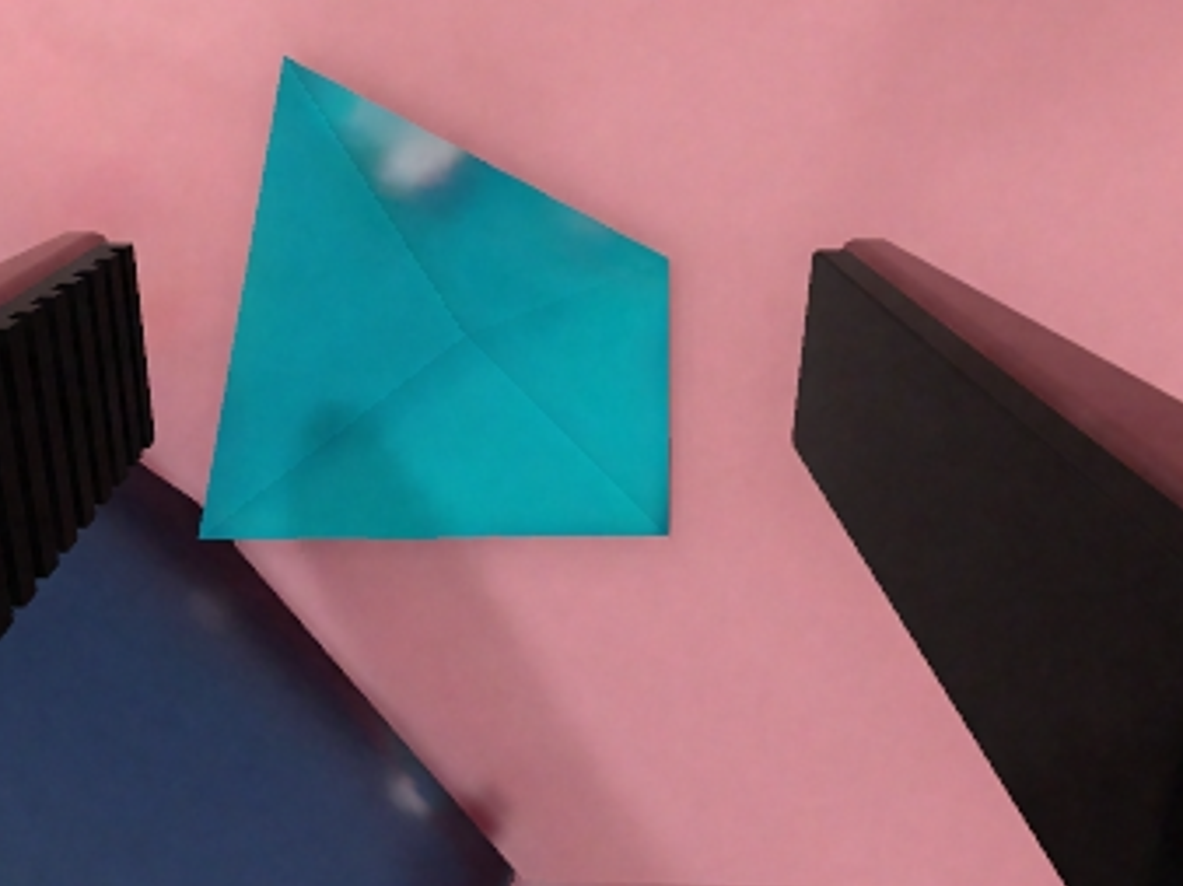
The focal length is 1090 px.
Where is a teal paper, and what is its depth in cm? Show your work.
Pixel: (523, 407)
Edge pixels: (241, 297), (667, 297)
Size in pixels = 667 - 241 = 426 px
True size ≈ 5.5 cm
Depth = focal length × true size / size in pixels = 1090 × 5.5 / 426 = 14.1 cm
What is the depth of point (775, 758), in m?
0.136
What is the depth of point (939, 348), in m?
0.074
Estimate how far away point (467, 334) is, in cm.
13.4
